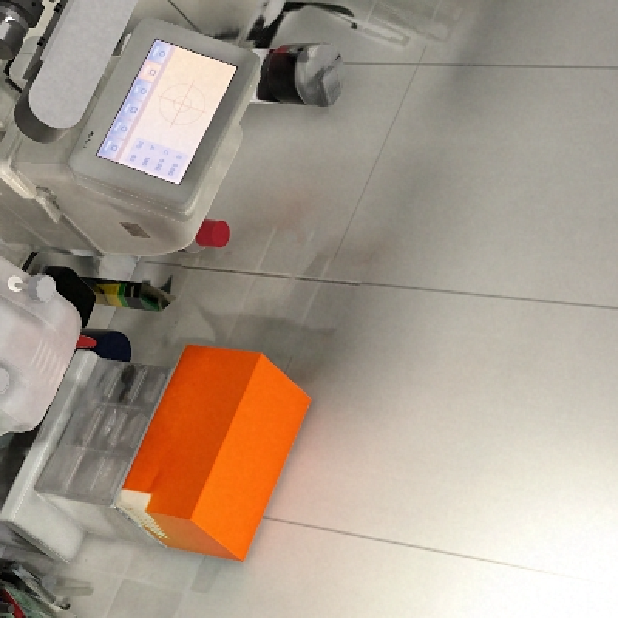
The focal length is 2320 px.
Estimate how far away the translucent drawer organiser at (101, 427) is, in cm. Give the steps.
True size ≈ 20.5 cm
Edges: (100, 534), (122, 361)
Size in the image = √((122 − 100)² + (534 − 361)²) = 174 px
Distance from the camera = focal length × true size ÷ size in the image = 2320 × 20.5 ÷ 174 = 273.3 cm
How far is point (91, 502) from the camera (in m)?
2.636
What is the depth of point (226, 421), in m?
2.569
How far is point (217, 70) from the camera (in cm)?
243.7
